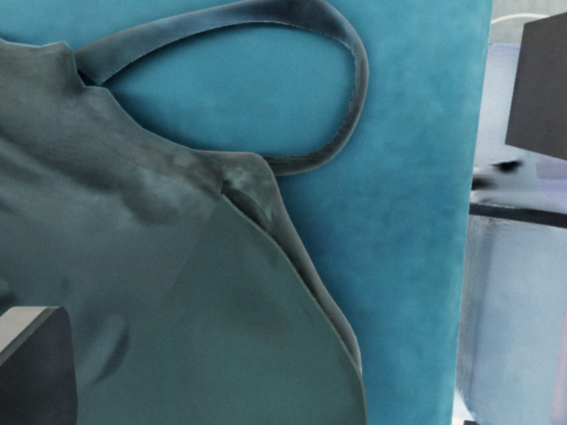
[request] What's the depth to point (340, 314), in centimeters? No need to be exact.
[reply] Roughly 37 centimeters.
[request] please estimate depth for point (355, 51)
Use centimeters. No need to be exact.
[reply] It's 36 centimeters away.
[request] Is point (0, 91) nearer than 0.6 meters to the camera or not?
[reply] yes
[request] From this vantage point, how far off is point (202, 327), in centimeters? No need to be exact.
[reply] Depth: 33 centimeters.
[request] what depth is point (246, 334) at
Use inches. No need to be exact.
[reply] I'd estimate 13 inches.
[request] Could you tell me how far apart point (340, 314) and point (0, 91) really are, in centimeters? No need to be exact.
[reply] Around 23 centimeters, point to point.
